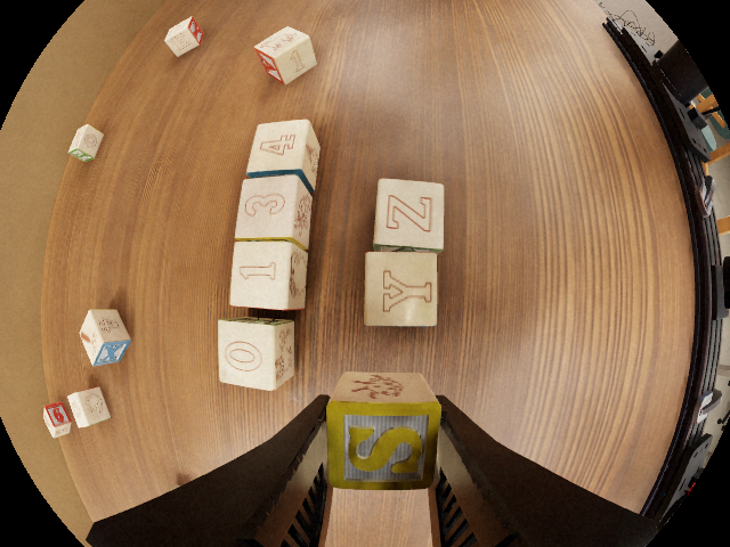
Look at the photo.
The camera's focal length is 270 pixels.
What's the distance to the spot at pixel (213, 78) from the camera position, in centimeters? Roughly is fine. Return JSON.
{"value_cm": 17}

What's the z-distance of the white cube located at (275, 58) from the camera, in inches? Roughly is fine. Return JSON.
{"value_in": 5}

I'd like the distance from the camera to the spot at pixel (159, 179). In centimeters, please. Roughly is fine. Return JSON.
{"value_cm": 16}

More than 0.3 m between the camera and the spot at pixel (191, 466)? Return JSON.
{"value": false}

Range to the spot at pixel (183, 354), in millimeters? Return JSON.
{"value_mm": 141}

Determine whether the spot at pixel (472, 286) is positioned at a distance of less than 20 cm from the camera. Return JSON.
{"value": true}

